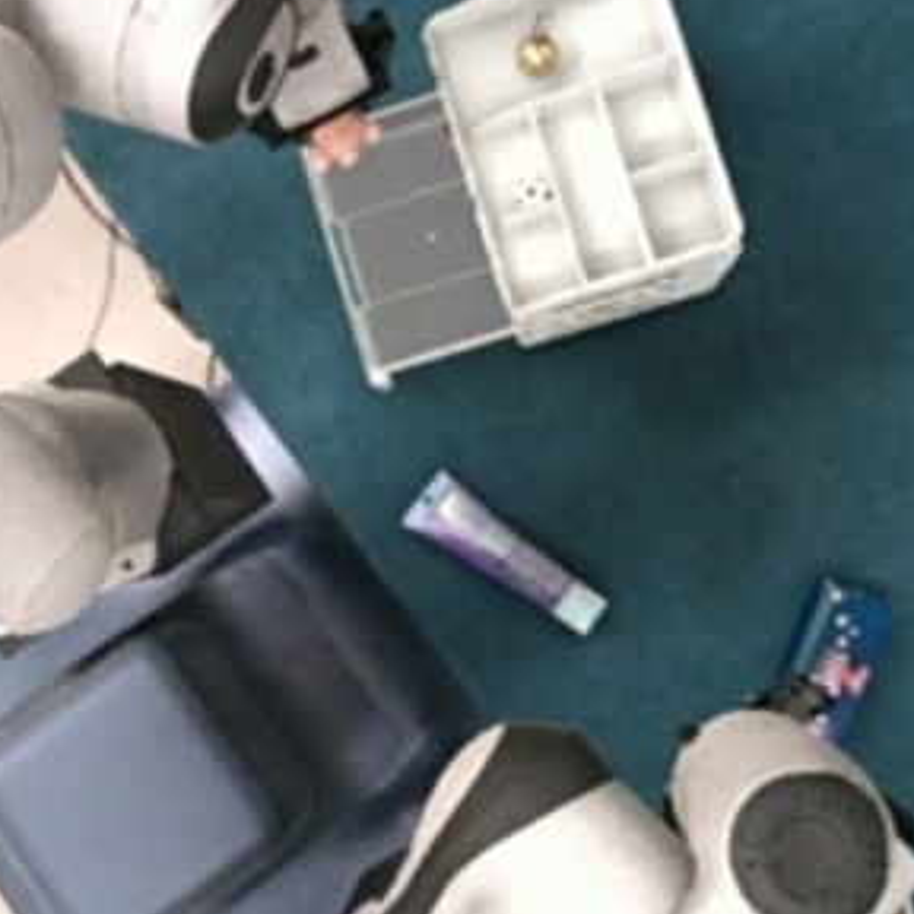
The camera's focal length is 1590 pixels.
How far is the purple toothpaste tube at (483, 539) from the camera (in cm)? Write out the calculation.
True size: about 13.7 cm
Opposite edges: (421, 495), (562, 596)
Size in pixels = sqrt((562 - 421)^2 + (596 - 495)^2) = 173 px
Distance from the camera = focal length * true size / size in pixels = 1590 * 13.7 / 173 = 125.9 cm
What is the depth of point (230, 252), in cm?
131.9
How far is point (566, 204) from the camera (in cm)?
108.3
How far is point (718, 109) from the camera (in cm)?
126.0
